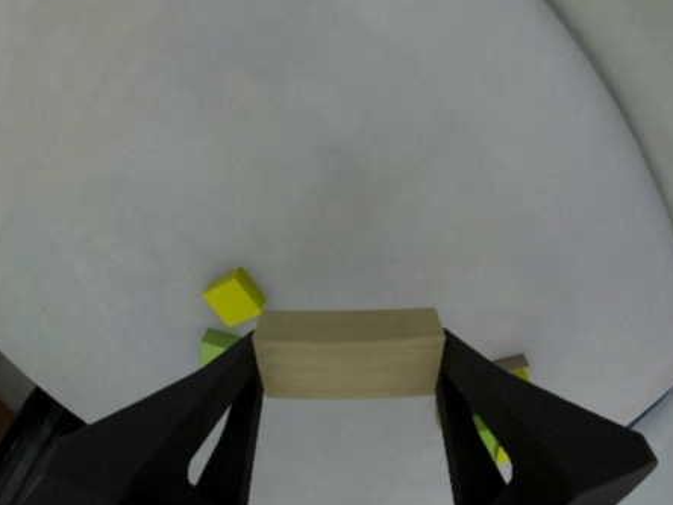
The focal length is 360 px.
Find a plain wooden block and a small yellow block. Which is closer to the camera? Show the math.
Plain wooden block: at (347, 343), depth: about 9.7 cm
Small yellow block: at (232, 305), depth: about 20.3 cm
Comparison: 9.7 < 20.3
Answer: plain wooden block
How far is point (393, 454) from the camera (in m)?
0.294
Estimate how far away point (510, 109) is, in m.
0.174
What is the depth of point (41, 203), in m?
0.191
